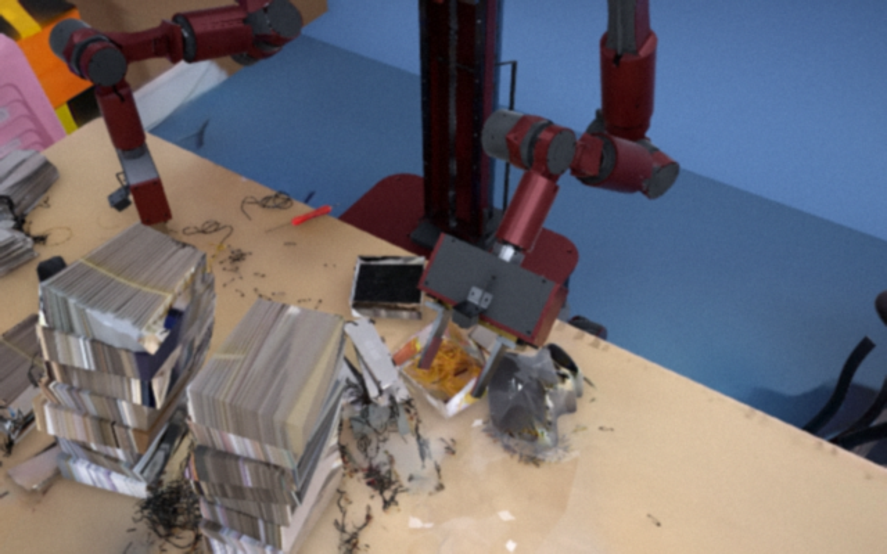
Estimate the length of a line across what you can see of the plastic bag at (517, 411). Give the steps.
Actual span ≈ 8.2 cm
Opposite edges: (505, 433), (539, 376)
Span in pixels = √((539 − 505)² + (433 − 376)²) = 66 px
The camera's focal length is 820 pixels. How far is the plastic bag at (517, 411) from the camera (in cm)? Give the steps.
Distance from the camera = focal length × actual span ÷ span in pixels = 820 × 8.2 ÷ 66 = 101.9 cm
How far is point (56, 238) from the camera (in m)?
1.283
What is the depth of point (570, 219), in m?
2.426
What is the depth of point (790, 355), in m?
2.062
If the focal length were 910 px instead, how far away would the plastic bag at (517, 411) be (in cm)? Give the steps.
Distance from the camera = focal length × actual span ÷ span in pixels = 910 × 8.2 ÷ 66 = 113.1 cm
